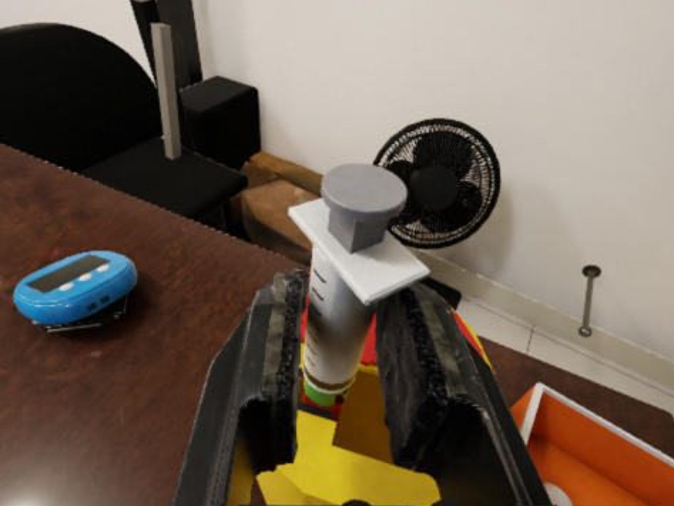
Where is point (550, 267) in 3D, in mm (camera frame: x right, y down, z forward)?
(639, 45, 1143)

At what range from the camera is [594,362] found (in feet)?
3.935

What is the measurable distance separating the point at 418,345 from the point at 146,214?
1.204ft

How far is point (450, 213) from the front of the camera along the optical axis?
3.263ft

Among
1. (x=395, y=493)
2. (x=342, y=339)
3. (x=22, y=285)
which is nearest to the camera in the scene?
(x=342, y=339)

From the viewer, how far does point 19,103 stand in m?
0.747

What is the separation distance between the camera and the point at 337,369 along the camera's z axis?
0.391 feet

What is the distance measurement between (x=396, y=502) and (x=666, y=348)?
1.364m

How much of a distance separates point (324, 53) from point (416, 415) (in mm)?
1210

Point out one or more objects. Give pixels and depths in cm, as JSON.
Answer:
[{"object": "syringe", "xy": [354, 285], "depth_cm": 8.1}, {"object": "blue rounded block", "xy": [101, 288], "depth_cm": 25.5}]

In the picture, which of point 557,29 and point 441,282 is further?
point 441,282

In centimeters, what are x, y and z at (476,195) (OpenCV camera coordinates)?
(35.2, -14.3, 95.9)

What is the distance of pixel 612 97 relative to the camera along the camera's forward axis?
2.772 feet

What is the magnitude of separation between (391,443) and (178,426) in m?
0.195

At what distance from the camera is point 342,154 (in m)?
1.281

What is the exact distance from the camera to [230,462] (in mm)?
58

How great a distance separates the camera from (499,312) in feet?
4.271

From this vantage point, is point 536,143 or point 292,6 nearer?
point 536,143
